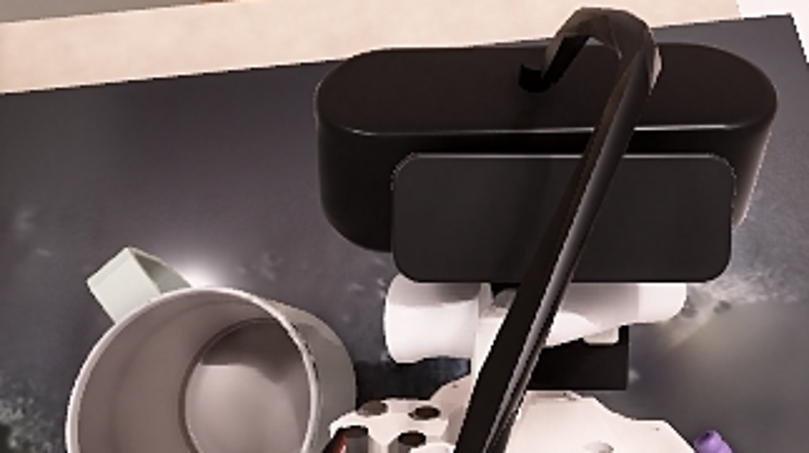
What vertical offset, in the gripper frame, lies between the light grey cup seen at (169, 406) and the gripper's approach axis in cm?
Down by 4.2 centimeters
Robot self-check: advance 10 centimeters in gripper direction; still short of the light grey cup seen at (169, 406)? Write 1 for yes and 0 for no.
0
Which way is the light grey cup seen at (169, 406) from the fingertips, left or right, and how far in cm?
Left by 13.3 centimeters
